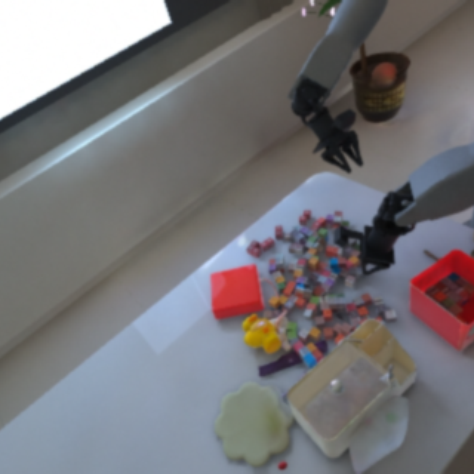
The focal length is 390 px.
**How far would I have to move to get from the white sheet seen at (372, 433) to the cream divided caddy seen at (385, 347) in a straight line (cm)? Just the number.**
16.7

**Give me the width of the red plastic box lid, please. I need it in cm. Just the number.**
13.2

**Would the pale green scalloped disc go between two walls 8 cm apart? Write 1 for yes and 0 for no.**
0

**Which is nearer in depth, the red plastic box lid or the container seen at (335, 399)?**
container

